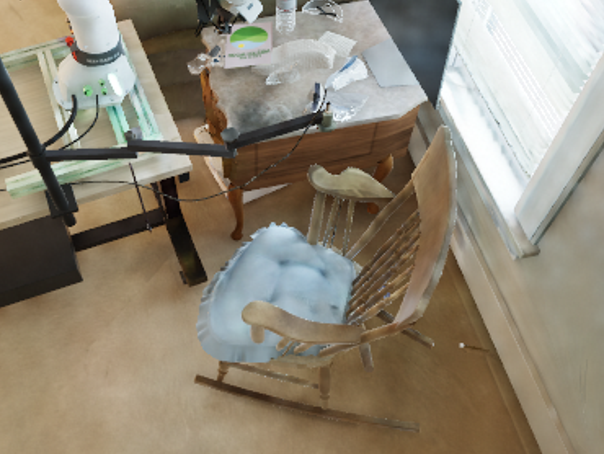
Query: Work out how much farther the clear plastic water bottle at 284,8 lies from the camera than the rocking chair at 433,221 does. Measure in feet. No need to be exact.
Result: My estimate is 2 feet.
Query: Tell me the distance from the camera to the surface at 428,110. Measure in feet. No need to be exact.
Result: The surface at 428,110 sits about 8 feet away.
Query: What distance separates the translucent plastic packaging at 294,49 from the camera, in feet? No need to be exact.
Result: Around 7 feet.
